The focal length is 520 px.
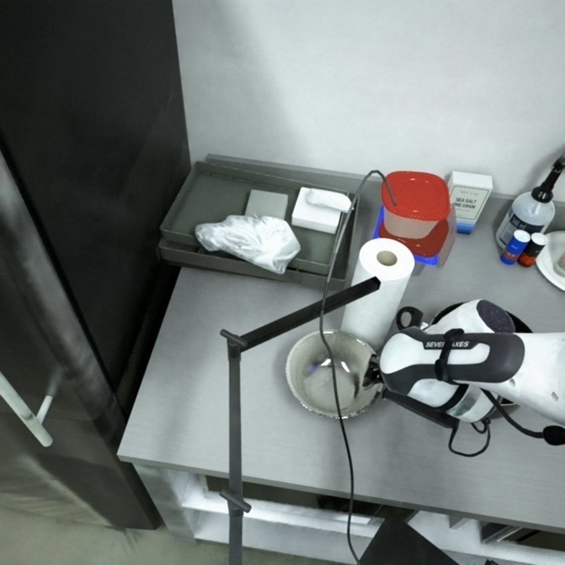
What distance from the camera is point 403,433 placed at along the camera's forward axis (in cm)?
105.3

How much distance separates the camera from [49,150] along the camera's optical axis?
678mm

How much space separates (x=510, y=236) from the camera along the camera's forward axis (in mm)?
1335

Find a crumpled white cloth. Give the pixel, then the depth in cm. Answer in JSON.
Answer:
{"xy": [239, 239], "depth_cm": 114.5}

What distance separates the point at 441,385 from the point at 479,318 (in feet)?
0.385

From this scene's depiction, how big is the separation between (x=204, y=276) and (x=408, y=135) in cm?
60.9

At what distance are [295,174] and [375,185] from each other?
0.711ft

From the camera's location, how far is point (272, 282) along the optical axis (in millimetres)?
1270

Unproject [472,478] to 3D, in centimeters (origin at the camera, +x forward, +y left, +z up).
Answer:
(100.4, -37.0, -38.2)

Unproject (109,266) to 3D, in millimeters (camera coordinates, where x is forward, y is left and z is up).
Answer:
(940, 316, 30)

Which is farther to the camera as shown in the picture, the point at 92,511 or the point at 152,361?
the point at 92,511

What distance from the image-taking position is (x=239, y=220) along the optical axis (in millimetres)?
1158

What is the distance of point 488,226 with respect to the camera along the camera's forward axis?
1427mm

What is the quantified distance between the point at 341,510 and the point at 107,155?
0.962m

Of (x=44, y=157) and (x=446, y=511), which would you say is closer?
(x=44, y=157)

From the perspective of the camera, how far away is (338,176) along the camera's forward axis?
4.507ft

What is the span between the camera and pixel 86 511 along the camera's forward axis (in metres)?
1.579

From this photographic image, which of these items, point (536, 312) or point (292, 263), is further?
point (536, 312)
